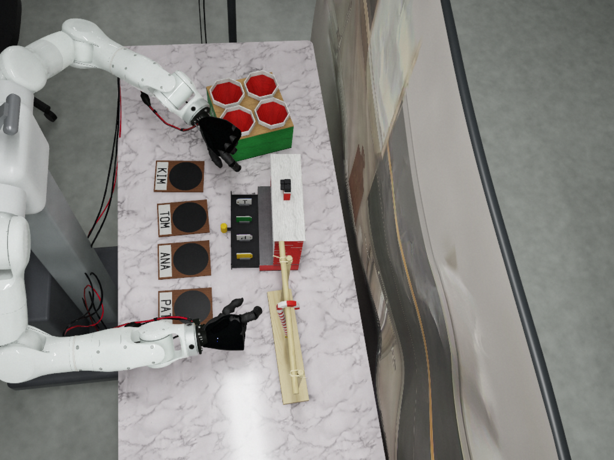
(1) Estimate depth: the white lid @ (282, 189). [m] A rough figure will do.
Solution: 1.7 meters
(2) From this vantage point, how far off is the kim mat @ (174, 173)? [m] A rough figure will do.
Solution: 2.0 meters
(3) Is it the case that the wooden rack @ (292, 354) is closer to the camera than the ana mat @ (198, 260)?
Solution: yes
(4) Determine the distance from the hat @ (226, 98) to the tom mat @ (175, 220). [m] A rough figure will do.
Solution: 0.4 meters
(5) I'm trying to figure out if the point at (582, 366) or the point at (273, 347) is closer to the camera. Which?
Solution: the point at (273, 347)
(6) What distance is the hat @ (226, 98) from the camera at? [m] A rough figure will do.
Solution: 2.0 meters
